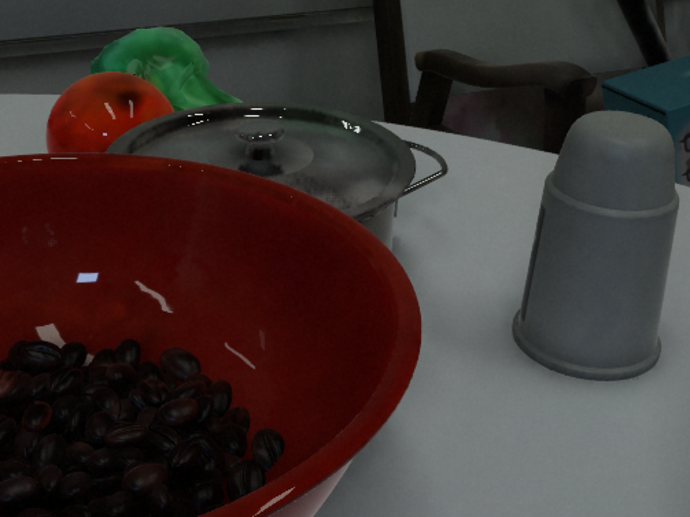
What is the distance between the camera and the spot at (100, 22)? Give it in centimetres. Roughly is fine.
121
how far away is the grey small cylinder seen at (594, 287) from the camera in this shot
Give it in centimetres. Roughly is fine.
29
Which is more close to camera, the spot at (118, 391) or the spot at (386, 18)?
spot at (118, 391)
